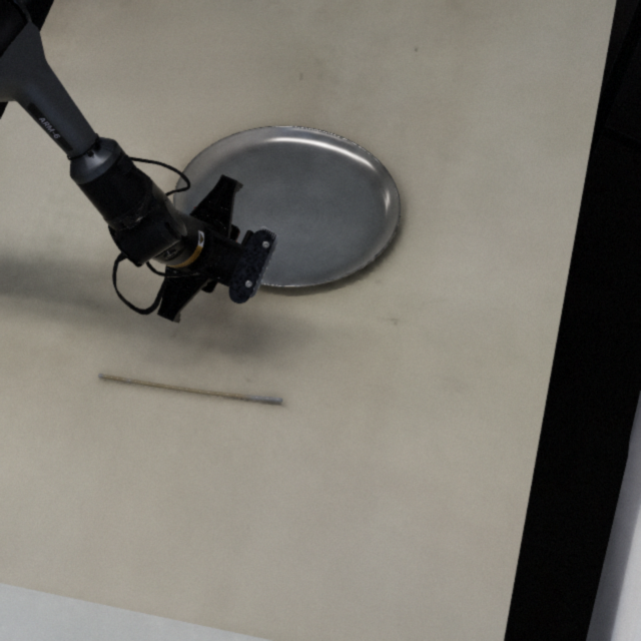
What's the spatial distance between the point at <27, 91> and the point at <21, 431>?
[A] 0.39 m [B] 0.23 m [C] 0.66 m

[A]

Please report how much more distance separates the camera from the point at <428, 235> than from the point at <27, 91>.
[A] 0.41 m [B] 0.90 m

[A]

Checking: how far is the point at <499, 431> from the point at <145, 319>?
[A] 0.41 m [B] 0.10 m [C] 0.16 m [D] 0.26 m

[A]

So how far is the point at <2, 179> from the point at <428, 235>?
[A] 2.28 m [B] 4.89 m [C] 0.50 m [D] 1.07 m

[C]

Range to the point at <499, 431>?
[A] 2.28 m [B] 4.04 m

[A]

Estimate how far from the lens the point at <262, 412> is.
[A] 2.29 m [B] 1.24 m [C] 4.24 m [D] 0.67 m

[A]

